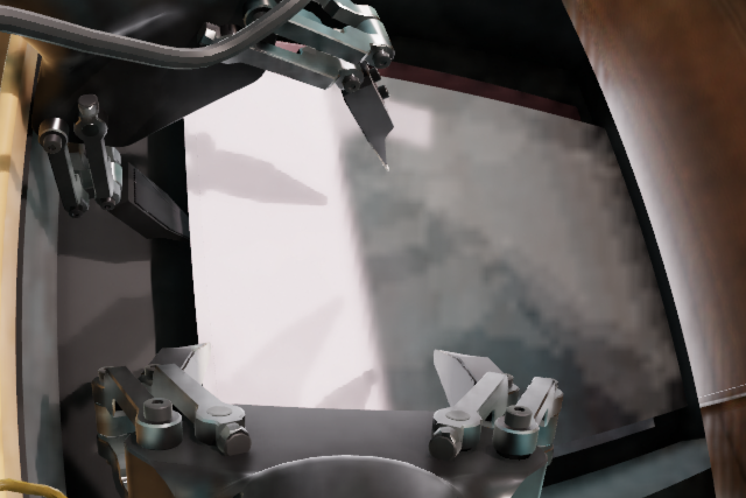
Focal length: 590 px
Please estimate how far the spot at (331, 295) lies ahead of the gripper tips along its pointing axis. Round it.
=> 0.03 m
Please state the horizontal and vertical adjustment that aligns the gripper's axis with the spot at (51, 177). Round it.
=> left 0.12 m, up 0.07 m
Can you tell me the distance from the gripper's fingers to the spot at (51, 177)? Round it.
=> 0.14 m
